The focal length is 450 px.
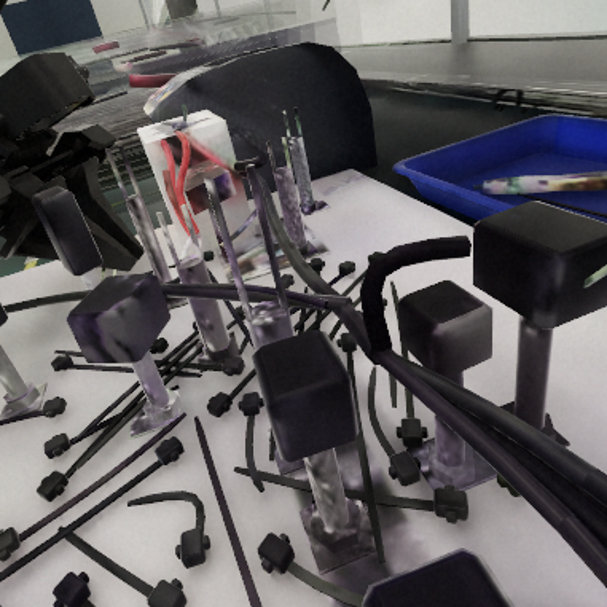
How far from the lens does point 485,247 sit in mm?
125

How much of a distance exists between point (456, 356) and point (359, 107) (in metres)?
0.385

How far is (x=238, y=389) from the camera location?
202 mm

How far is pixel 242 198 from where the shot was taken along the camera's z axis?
33.0cm

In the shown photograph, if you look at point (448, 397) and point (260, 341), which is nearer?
point (448, 397)

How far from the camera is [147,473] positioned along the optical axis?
0.173 m

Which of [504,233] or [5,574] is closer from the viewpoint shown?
[504,233]

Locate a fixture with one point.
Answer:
[536, 242]

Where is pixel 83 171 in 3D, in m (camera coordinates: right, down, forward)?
(-0.152, -0.092, 0.291)

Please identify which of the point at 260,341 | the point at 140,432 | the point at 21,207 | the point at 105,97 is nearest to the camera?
the point at 260,341

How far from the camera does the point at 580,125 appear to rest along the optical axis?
1.298ft

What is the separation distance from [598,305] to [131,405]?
18.1cm

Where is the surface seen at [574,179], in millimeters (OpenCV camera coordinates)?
(200, -94, 338)

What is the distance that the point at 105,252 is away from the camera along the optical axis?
29.2cm

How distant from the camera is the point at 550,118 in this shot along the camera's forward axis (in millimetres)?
418

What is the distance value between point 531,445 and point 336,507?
66 mm

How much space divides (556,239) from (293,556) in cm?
11.4

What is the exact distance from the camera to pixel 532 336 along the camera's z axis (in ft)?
0.440

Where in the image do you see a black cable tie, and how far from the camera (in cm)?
(279, 547), 13.9 cm
